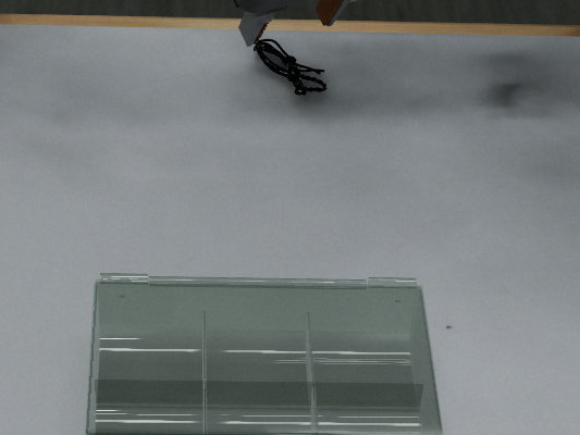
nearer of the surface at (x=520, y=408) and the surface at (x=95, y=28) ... The surface at (x=520, y=408)
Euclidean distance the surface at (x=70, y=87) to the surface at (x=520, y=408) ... 1.3 feet
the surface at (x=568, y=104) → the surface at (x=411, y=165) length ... 0.4 feet
